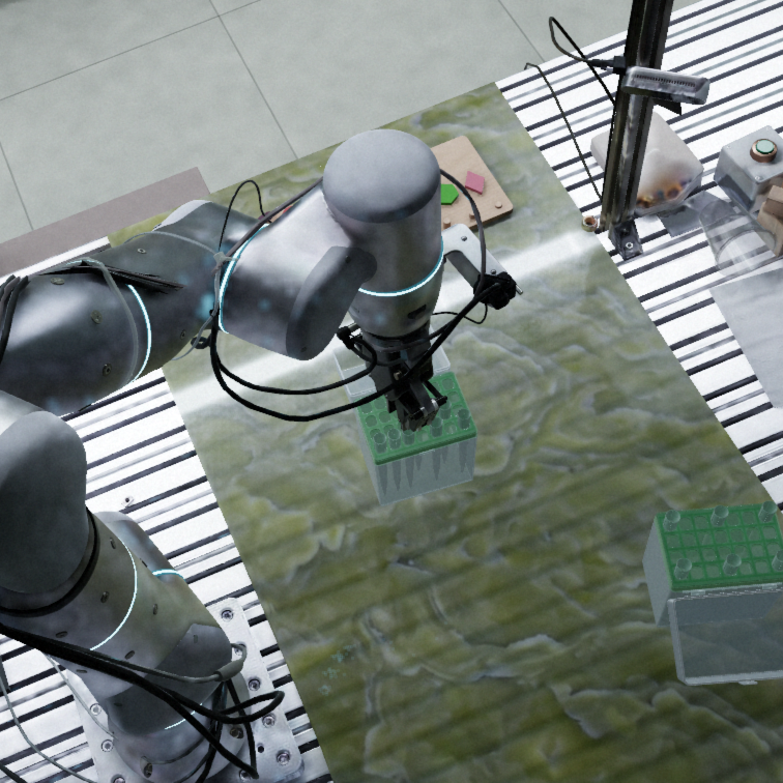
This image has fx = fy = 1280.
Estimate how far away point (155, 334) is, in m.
0.934
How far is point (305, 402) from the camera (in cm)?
166.2
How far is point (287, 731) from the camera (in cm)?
143.4
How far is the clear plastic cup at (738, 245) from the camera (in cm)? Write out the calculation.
Real size ≈ 10.4 cm
Opposite edges: (702, 209), (760, 267)
Size in pixels = √((760 - 702)² + (267 - 209)²) = 82 px
Distance = focal length × real size / size in pixels = 1280 × 10.4 / 82 = 162.3 cm
